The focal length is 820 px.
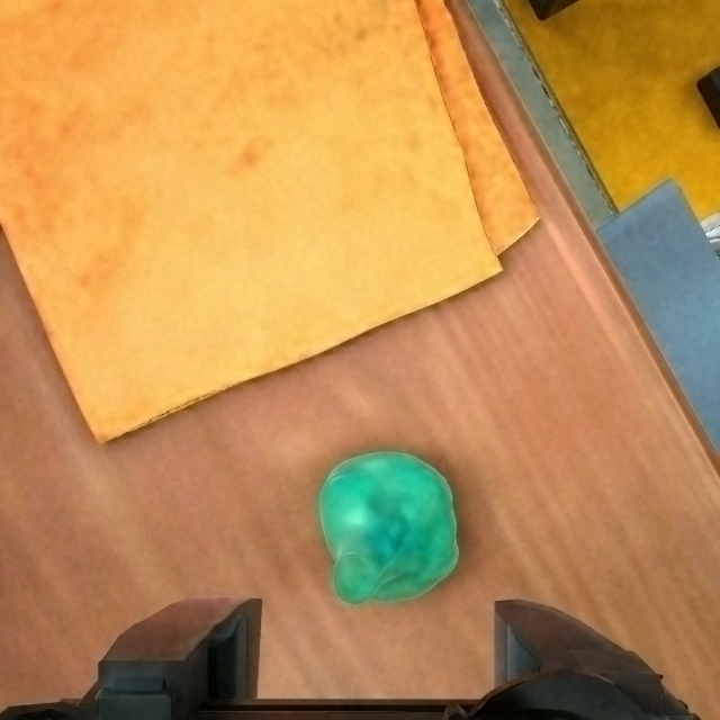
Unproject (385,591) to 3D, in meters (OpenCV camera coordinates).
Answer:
(0.008, 0.073, 0.257)

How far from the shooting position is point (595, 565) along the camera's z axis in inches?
11.07

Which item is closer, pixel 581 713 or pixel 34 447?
pixel 581 713

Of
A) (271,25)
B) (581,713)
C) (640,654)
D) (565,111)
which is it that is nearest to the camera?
(581,713)

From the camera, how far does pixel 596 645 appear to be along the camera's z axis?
0.142m

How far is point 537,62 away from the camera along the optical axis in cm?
77.8

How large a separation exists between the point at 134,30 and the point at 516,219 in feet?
0.455

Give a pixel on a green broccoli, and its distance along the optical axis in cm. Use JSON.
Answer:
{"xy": [406, 513], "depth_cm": 24.8}

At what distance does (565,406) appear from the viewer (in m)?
0.278

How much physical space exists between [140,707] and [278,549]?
16.3 cm

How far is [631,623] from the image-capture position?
282mm

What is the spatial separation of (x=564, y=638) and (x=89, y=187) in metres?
0.205

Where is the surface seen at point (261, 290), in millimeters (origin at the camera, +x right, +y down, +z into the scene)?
(-33, -23, 270)

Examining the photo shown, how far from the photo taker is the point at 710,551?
28.1cm

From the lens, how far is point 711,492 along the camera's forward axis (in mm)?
279

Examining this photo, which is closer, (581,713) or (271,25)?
(581,713)

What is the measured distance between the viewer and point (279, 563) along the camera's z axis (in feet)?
0.926

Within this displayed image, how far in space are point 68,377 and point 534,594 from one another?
0.175 m
